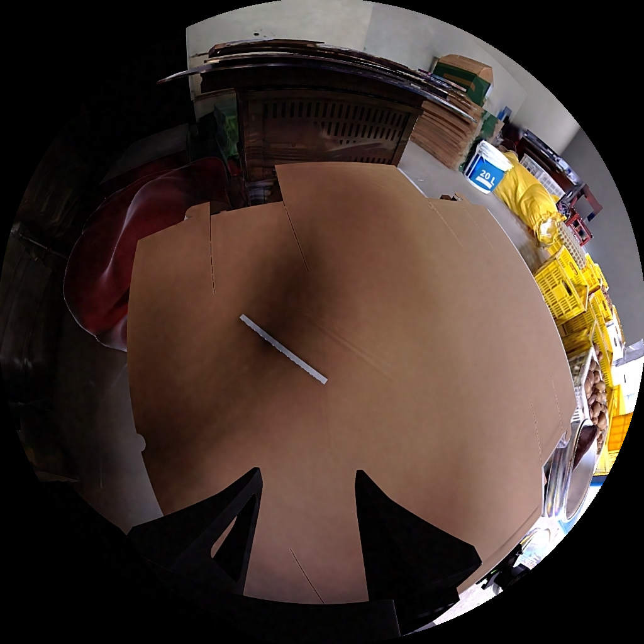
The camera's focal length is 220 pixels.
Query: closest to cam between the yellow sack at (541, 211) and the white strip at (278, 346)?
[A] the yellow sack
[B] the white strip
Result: B
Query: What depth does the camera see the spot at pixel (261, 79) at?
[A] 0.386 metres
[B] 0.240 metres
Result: B
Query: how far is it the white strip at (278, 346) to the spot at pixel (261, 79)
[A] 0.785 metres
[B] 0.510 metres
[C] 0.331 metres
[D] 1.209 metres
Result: B
